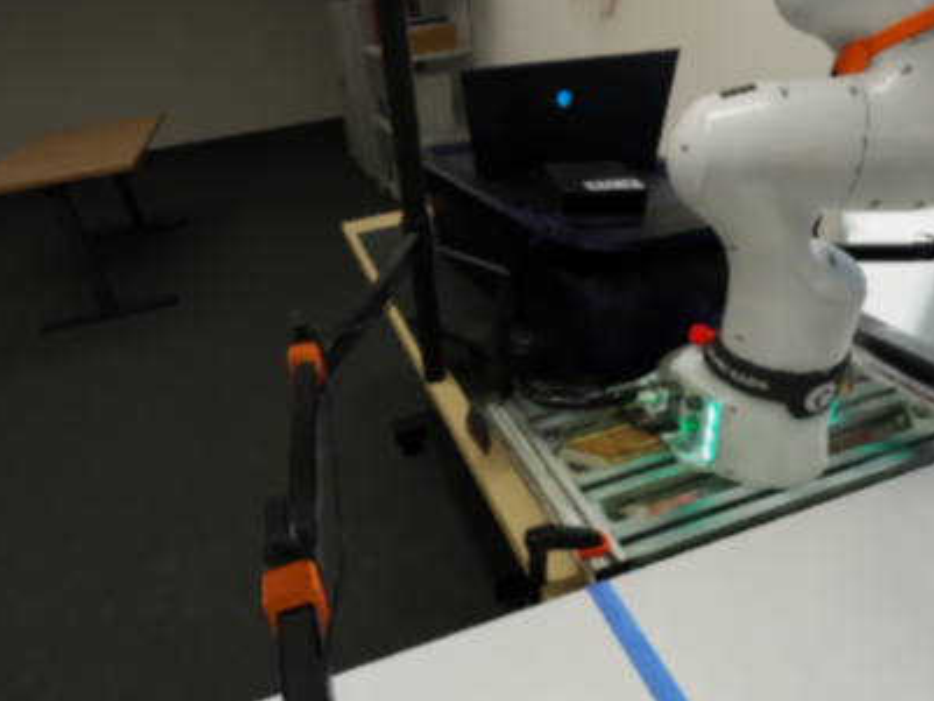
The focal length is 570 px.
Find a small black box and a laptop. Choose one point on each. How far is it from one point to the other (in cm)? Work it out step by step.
Small black box: at (597, 185), depth ≈ 78.9 cm
Laptop: at (548, 96), depth ≈ 87.2 cm
Offset in the image plane ≈ 16.5 cm
Depth offset = 87.2 - 78.9 = 8.3 cm
Distance = √(offset in the image plane² + depth offset²) = √(16.5² + 8.3²) = 18.5 cm
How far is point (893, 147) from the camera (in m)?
0.426
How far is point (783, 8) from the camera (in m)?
0.467
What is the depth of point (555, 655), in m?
0.490
